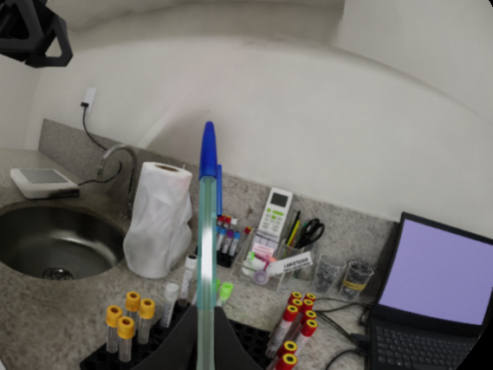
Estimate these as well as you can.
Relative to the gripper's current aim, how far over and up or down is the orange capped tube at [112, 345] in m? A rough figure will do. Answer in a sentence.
Correction is 0.10 meters to the left and 0.13 meters down.
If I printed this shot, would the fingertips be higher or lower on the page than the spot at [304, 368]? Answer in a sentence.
In the shot, the fingertips appear higher than the spot at [304, 368].
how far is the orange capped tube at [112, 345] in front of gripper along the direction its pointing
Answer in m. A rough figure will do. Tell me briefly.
Something like 0.05 meters.
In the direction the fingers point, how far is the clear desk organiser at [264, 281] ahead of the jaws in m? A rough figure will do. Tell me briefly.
0.29 meters from the fingertips.
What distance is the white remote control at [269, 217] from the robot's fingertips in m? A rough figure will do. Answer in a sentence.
I estimate 0.43 meters.
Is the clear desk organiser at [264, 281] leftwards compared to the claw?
No
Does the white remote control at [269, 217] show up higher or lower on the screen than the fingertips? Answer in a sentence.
The white remote control at [269, 217] is higher in the shot.
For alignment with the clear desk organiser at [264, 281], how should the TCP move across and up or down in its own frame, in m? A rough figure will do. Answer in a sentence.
In the end effector's frame, pointing the fingers straight at the clear desk organiser at [264, 281] calls for a shift of 0.11 meters to the right and 0.23 meters down.
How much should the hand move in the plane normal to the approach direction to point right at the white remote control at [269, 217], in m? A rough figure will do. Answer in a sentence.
In the tool frame, pointing the fingers straight at the white remote control at [269, 217] calls for a shift of 0.13 meters to the right and 0.12 meters down.
